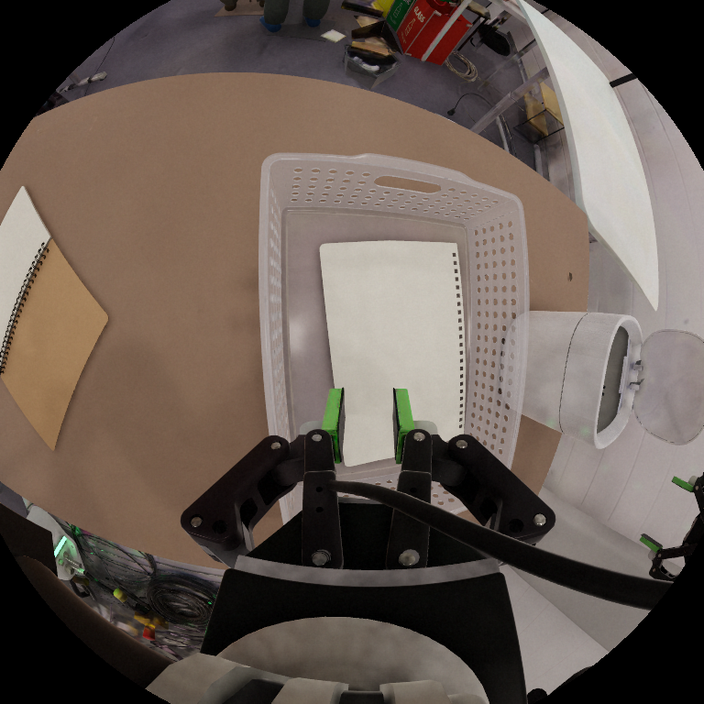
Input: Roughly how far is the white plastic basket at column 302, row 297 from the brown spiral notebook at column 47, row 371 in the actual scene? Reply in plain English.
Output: A straight line from the white plastic basket at column 302, row 297 to the brown spiral notebook at column 47, row 371 would be 31.0 centimeters long.
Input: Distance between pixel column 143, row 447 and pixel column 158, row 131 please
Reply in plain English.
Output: The distance separating pixel column 143, row 447 and pixel column 158, row 131 is roughly 32.8 centimeters.
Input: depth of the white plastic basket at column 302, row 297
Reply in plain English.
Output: The white plastic basket at column 302, row 297 has a depth from the camera of 22.6 centimeters.
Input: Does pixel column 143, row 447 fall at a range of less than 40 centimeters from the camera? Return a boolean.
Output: true
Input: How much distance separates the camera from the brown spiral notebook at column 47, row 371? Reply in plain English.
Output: The distance from the camera to the brown spiral notebook at column 47, row 371 is 16.4 centimeters.
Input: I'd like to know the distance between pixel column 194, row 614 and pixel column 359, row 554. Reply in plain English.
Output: The actual distance between pixel column 194, row 614 and pixel column 359, row 554 is close to 83.2 centimeters.
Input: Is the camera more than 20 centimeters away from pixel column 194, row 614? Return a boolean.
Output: true
